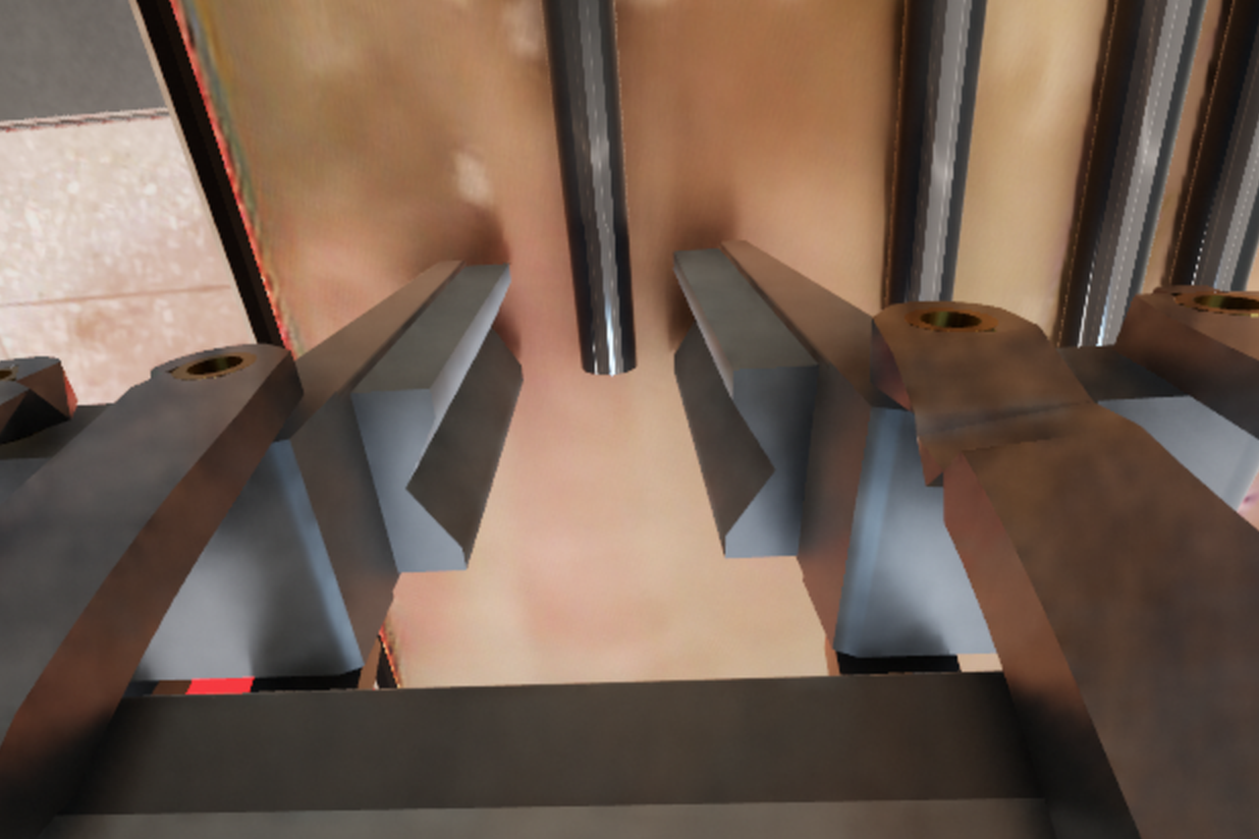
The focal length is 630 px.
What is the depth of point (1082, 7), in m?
0.09
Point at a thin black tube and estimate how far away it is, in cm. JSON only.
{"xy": [577, 102], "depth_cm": 9.1}
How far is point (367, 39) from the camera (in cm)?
9.5
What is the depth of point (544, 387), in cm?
12.3
